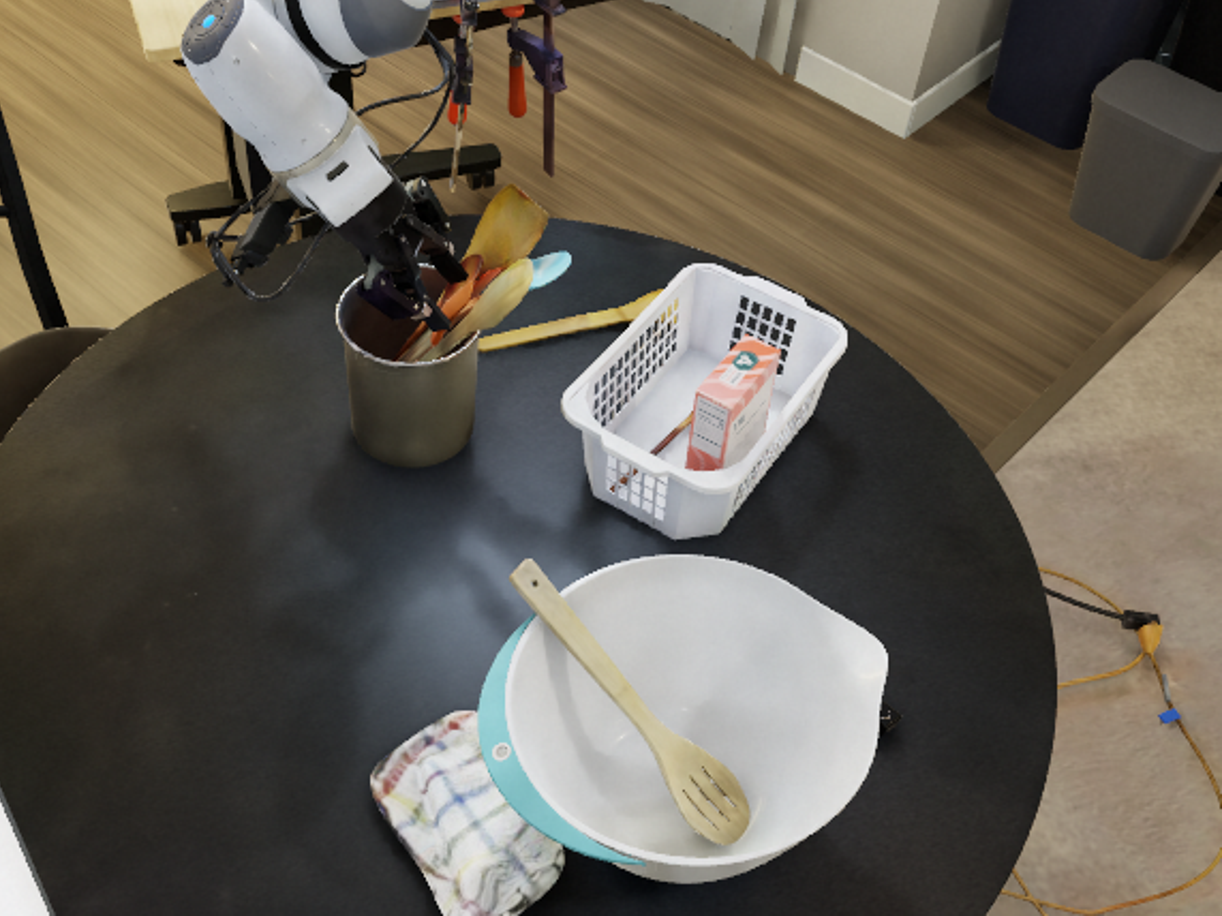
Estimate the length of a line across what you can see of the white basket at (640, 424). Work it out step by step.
True span ≈ 29.5 cm
Edges: (610, 504), (778, 287)
Apparent span = √((778 - 610)² + (504 - 287)²) = 274 px
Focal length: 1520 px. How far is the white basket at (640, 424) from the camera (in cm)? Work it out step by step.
Distance = focal length × true span / apparent span = 1520 × 29.5 / 274 = 163.6 cm
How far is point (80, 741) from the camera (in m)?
1.33
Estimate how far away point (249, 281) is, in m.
1.74
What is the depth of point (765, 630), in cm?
130.9
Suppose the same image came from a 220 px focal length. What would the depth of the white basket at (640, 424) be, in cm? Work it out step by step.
Distance = focal length × true span / apparent span = 220 × 29.5 / 274 = 23.7 cm
